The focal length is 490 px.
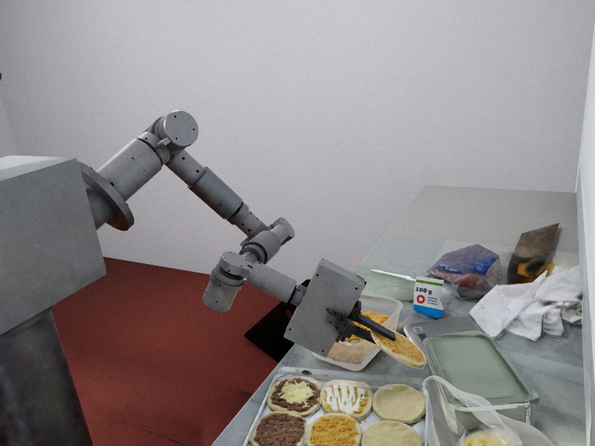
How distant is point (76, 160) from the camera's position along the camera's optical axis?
2.631 feet

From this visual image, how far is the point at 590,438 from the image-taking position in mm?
768

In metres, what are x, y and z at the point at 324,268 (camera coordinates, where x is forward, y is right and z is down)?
(0.818, 0.045, 0.076)

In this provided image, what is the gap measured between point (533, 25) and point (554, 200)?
0.83 meters

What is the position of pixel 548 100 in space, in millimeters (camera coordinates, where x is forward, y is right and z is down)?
(2226, 1145, -559)

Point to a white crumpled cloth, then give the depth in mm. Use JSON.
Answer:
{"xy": [527, 316], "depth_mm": 1136}

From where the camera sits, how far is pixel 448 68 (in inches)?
93.36

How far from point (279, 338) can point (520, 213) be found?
1.39m

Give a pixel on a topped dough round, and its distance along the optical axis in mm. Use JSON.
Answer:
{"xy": [406, 352], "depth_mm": 819}

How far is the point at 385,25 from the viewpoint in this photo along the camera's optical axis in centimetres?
243.4

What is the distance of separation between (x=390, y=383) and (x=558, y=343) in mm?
392

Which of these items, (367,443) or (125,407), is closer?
(367,443)

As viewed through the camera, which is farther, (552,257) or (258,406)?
(552,257)

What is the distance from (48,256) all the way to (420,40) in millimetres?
2117

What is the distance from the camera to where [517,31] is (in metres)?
2.19

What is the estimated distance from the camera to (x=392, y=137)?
2623mm

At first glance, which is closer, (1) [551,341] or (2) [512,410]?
(2) [512,410]

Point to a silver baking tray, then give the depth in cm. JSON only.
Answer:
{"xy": [263, 409], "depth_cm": 95.3}

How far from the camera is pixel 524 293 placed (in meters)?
1.21

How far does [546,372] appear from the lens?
0.98 m
